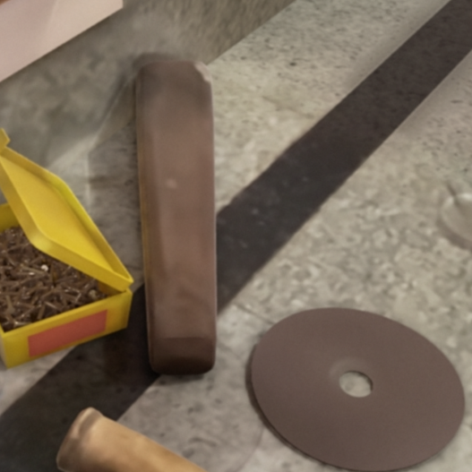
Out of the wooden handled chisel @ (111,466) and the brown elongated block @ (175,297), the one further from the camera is the brown elongated block.
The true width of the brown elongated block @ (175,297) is 4.7 cm.
